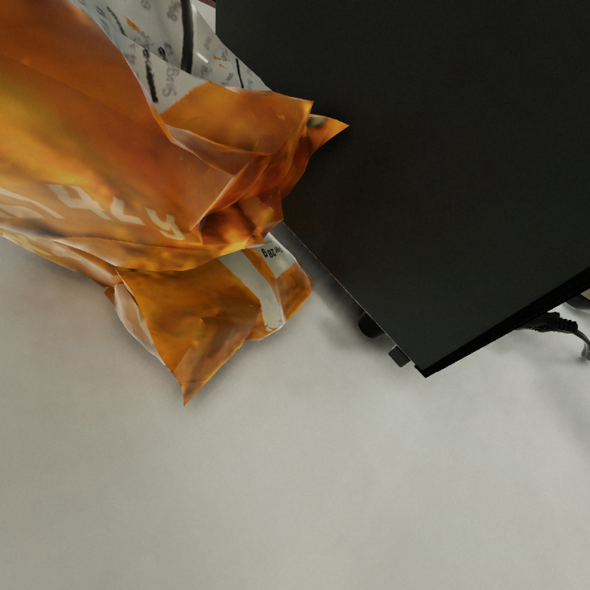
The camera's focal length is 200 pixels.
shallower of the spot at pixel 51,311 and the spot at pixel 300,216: the spot at pixel 51,311
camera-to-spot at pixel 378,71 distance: 70 mm
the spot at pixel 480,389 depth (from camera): 136 mm
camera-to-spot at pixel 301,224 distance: 124 mm
